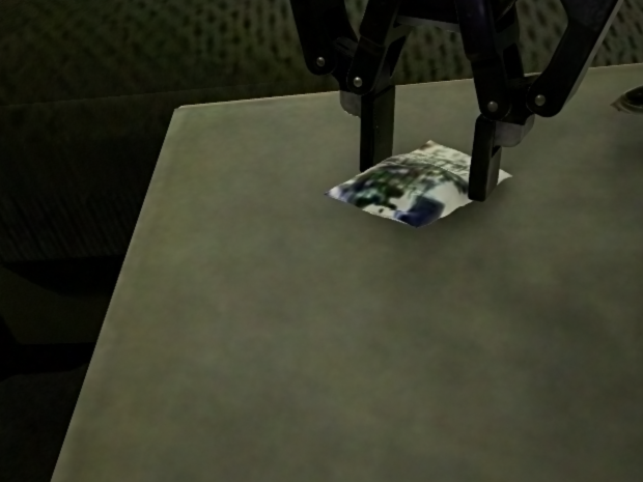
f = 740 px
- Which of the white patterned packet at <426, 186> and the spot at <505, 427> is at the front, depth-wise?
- the spot at <505, 427>
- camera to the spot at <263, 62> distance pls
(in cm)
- 53.9 centimetres
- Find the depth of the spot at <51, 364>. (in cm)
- 90.8 centimetres
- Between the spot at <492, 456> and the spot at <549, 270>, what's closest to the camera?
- the spot at <492, 456>
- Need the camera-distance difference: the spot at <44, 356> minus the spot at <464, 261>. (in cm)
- 60.2 centimetres
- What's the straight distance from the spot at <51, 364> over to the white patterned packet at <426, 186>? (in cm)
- 72.2 centimetres
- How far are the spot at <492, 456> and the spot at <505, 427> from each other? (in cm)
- 1.3 centimetres
